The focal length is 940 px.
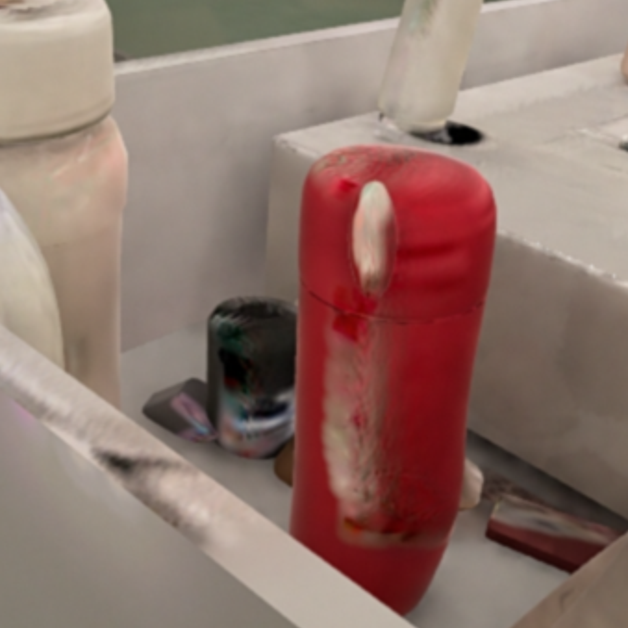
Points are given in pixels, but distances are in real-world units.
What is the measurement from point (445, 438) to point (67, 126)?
0.168 meters

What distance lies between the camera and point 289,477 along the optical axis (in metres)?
0.433

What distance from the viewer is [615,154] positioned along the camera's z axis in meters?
0.515

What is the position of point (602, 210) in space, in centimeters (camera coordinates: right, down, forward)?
(13.6, -4.9, 44.1)

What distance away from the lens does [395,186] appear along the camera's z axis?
11.40 inches

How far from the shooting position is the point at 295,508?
355 mm

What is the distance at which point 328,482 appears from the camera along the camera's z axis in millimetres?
328

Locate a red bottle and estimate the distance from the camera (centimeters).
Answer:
(386, 491), 32.3 centimeters

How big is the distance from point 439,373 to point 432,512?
0.193 ft

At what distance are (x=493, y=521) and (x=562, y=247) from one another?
0.408ft

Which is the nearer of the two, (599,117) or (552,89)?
(599,117)

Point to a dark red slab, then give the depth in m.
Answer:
[521,527], 0.413 m

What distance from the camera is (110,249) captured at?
366 mm

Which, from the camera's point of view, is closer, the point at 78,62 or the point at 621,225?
the point at 78,62

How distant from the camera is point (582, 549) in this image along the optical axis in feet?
1.322

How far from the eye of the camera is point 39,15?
30.9 cm

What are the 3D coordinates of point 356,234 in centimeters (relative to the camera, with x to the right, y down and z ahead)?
(1.3, -2.3, 28.0)

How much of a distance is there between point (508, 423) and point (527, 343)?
1.75 inches

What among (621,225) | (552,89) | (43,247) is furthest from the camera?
(552,89)
